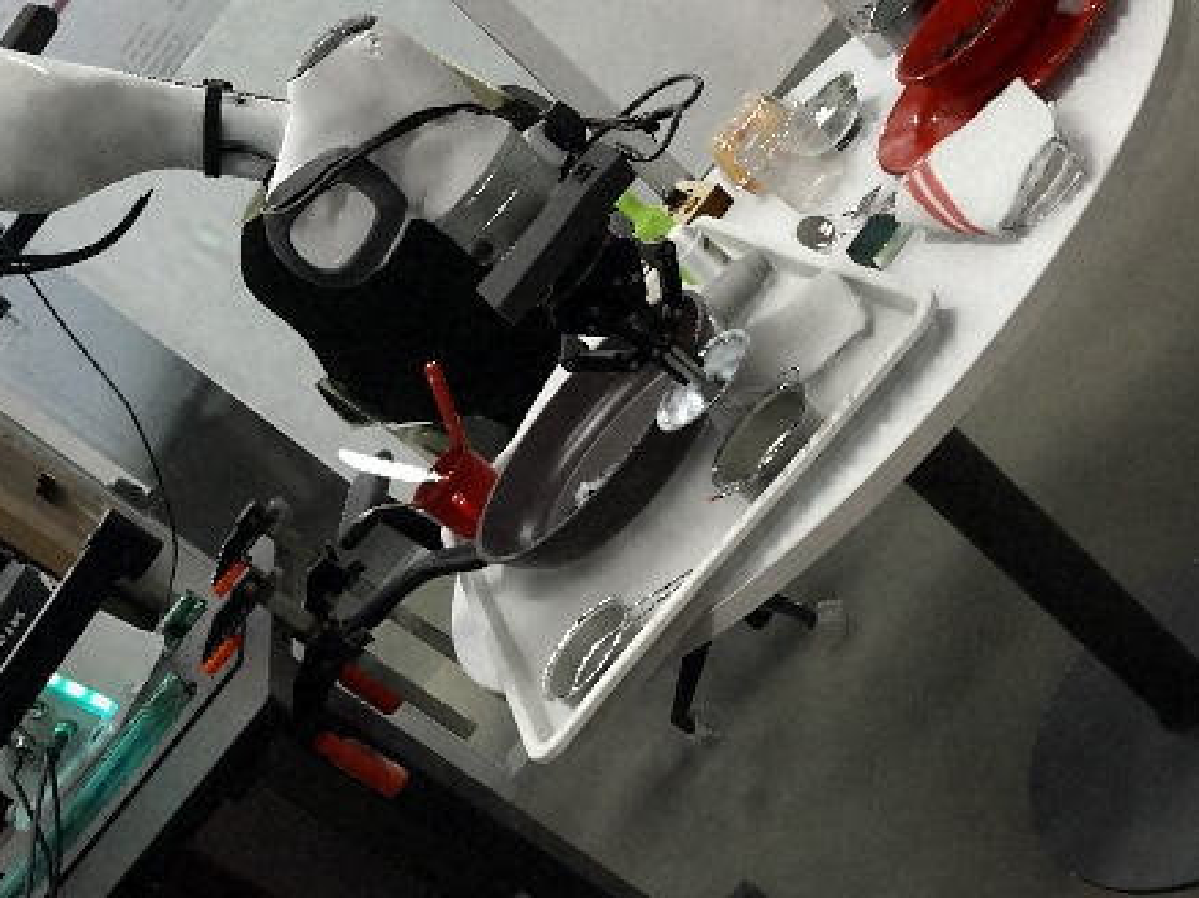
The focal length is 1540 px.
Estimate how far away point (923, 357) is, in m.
1.11
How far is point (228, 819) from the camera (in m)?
2.36
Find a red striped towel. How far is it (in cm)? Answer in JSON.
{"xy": [1006, 187], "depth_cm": 109.1}
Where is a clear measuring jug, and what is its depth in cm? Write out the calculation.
Location: (803, 184)
Endpoints: (765, 185), (821, 130)
Apparent span = sqrt((821 - 765)^2 + (185 - 130)^2) = 78 px
True span ≈ 7.1 cm
Depth = focal length * true span / apparent span = 1540 * 7.1 / 78 = 140.2 cm
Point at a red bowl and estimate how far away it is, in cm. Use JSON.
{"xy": [981, 61], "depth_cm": 125.8}
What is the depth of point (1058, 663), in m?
2.02
